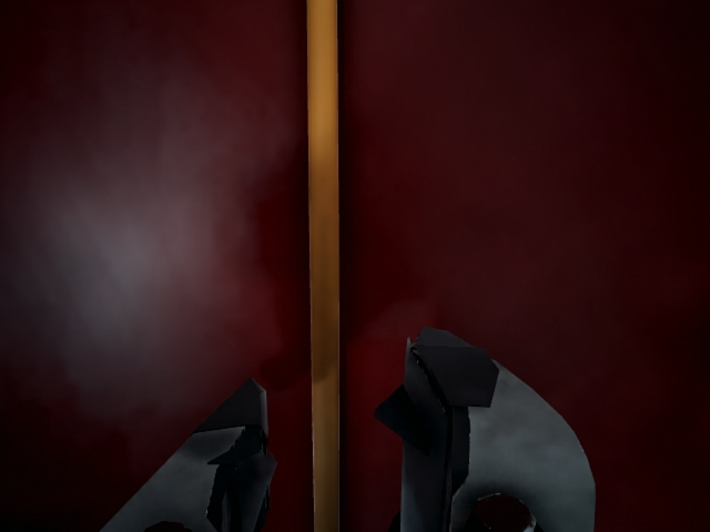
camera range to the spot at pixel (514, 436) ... 88 mm
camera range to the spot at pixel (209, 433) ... 111 mm
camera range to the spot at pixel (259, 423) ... 114 mm
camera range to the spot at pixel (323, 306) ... 137 mm
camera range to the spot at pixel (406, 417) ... 102 mm
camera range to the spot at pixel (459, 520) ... 85 mm
